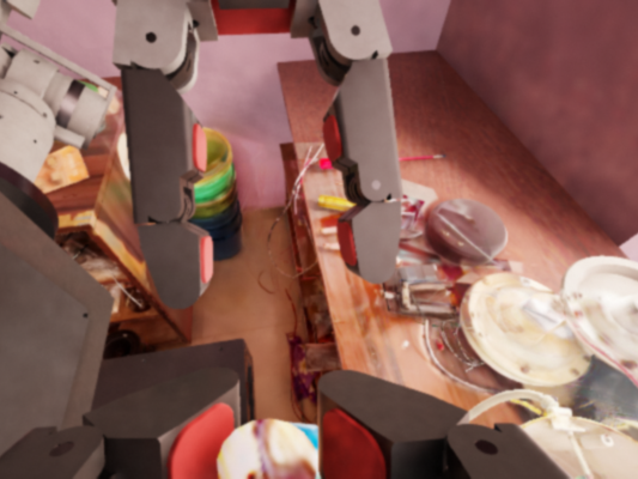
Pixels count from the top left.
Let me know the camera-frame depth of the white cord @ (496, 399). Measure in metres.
0.32 m
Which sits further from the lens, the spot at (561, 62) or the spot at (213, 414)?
the spot at (561, 62)
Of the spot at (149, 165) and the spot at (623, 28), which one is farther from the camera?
the spot at (623, 28)
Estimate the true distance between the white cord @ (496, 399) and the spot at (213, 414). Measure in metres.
0.31 m
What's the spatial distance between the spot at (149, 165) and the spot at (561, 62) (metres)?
0.89 m
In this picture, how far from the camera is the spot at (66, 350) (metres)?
0.28 m
